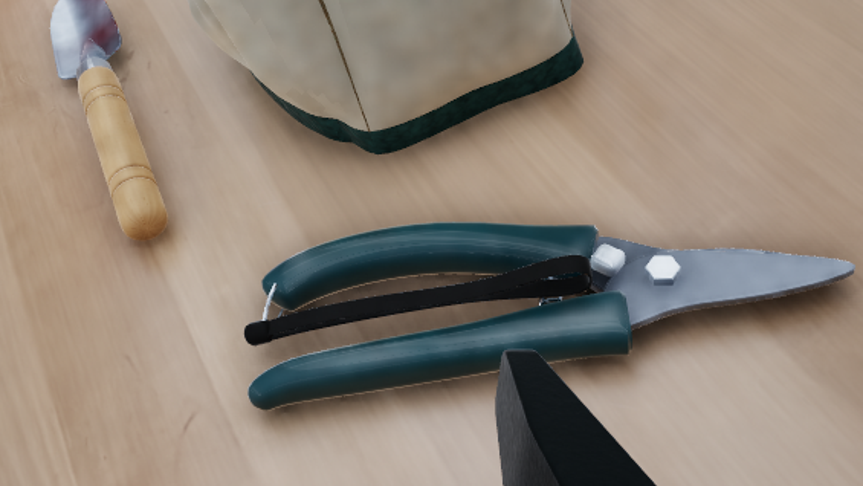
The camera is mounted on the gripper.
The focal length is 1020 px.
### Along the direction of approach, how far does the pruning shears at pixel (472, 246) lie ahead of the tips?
Approximately 15.4 centimetres.

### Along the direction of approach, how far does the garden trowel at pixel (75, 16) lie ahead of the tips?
Approximately 33.7 centimetres.

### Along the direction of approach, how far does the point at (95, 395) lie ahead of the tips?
Approximately 13.9 centimetres.

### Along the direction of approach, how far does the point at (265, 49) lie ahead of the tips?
Approximately 20.3 centimetres.

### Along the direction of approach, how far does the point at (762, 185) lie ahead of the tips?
Approximately 16.9 centimetres.

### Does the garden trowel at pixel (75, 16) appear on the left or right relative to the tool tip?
Left.

